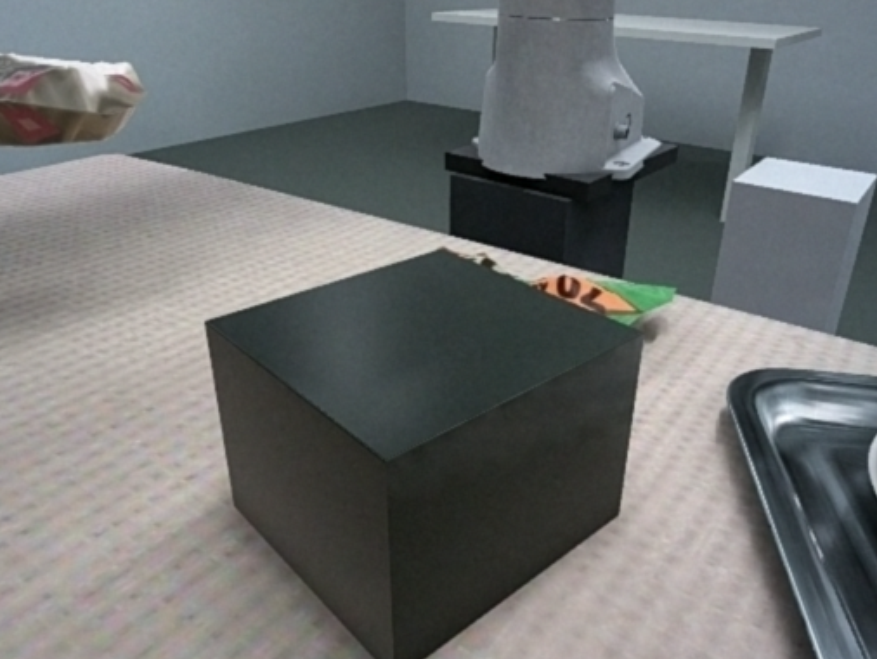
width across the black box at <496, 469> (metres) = 0.139
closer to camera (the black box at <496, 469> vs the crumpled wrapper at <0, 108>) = black box
